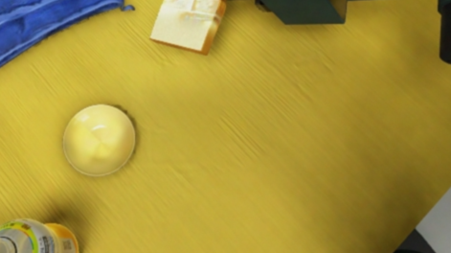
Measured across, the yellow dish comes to 10 cm.
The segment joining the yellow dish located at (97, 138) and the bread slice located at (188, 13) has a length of 21 cm.
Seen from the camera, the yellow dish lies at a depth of 64 cm.
